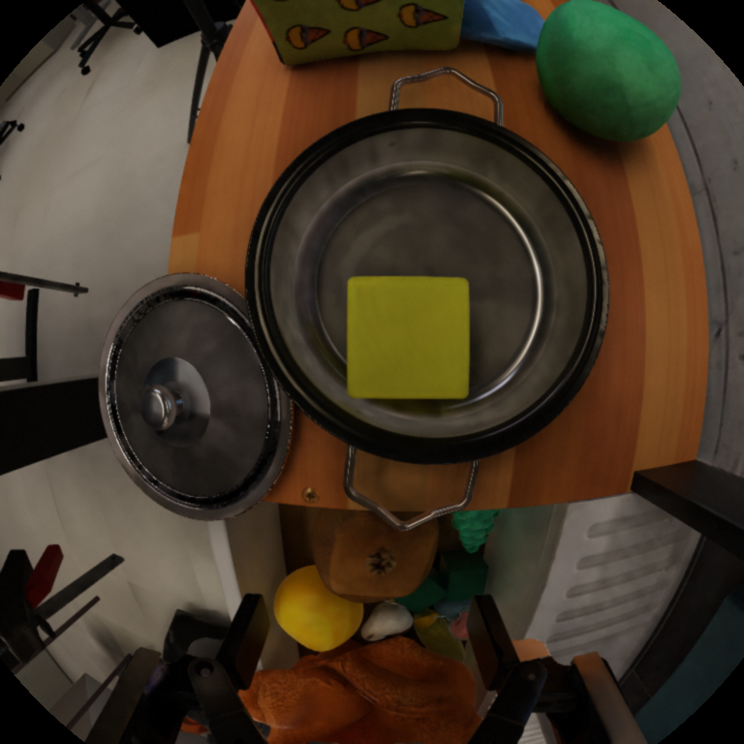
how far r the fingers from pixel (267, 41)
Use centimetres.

~27.5 centimetres

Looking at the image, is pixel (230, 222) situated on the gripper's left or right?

left

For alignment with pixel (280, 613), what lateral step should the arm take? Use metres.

left by 0.056 metres

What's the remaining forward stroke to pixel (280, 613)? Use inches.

~1.5 inches

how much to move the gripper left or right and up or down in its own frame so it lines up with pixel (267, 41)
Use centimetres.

left by 5.2 centimetres; up by 27.0 centimetres

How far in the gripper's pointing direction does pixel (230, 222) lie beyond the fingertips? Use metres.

~0.007 metres

